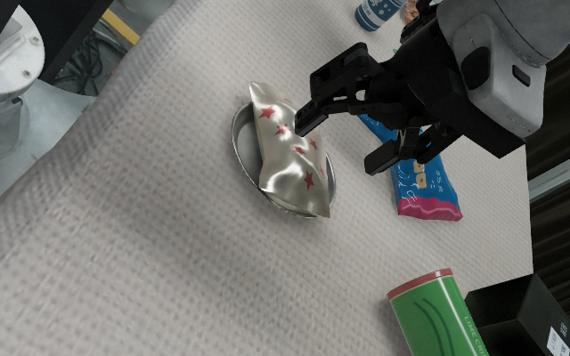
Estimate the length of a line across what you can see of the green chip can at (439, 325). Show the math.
Actual span ≈ 6.9 cm
Endpoints: (406, 340), (469, 313)
Span in pixels = √((469 - 406)² + (340 - 313)²) = 69 px
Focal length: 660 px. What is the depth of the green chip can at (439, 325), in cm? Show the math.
Depth = focal length × actual span / span in pixels = 660 × 6.9 / 69 = 66.0 cm
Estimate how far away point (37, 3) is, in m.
1.166
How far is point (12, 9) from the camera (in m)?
0.725
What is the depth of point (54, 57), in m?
1.226
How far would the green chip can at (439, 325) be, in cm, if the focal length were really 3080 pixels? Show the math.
Depth = focal length × actual span / span in pixels = 3080 × 6.9 / 69 = 308.0 cm
